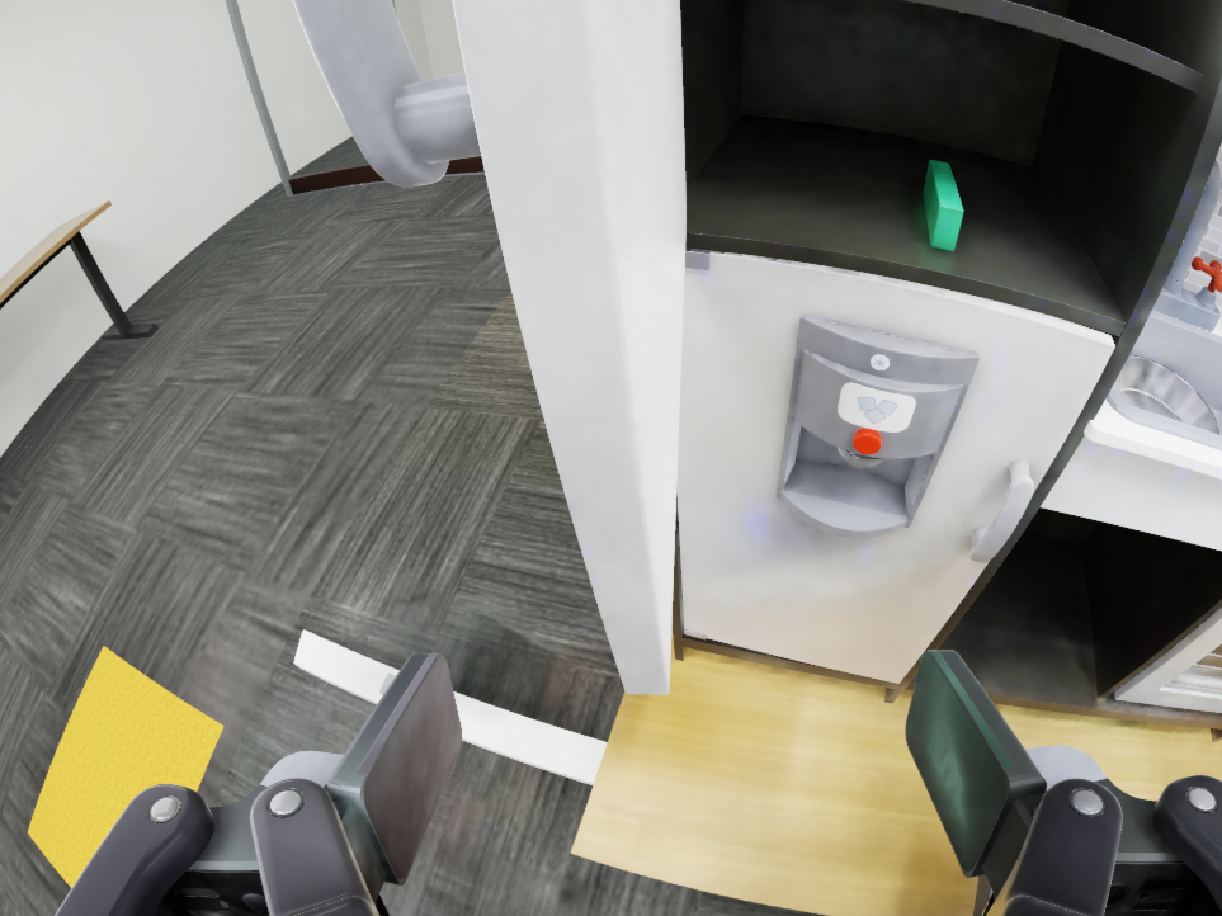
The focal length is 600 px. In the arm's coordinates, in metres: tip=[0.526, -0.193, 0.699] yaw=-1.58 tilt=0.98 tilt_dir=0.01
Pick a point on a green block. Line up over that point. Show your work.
Green block: pixel (944, 227)
Spot straight below the gripper: (697, 865)
Offset right in the picture ≈ 0.152 m
Offset up in the picture ≈ 0.260 m
Picture right, in the arm's axes = (cos(yaw), sin(yaw)) = (cos(-1.58), sin(-1.58)) = (-0.009, -1.000)
Picture up, in the arm's axes = (-sin(yaw), cos(yaw)) = (1.000, -0.009)
Move = offset right × picture right + offset up × picture up = 0.152 × (-0.009, -1.000) + 0.260 × (1.000, -0.009) = (0.259, -0.154) m
New position = tip + move = (0.526, -0.193) + (0.259, -0.154) = (0.785, -0.347) m
Distance to move = √(0.259² + (-0.154)²) = 0.301 m
Lined up before moving (within 0.02 m)? 0.301 ≥ 0.02, so no
